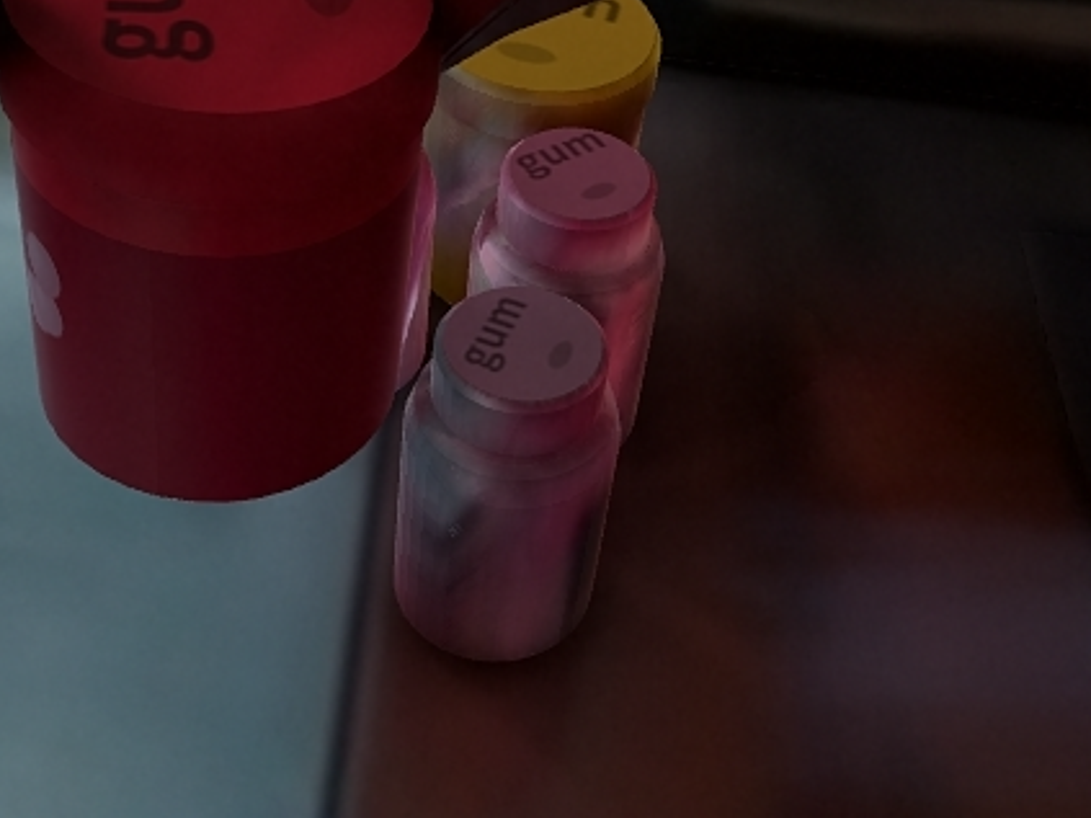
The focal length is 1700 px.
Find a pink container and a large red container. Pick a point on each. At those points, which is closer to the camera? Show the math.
Pink container: at (491, 527), depth: about 36.3 cm
Large red container: at (292, 329), depth: about 26.1 cm
Compare the depths: 26.1 < 36.3
Answer: large red container
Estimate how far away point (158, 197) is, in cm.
23.7
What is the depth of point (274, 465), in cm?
28.1
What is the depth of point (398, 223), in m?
0.269
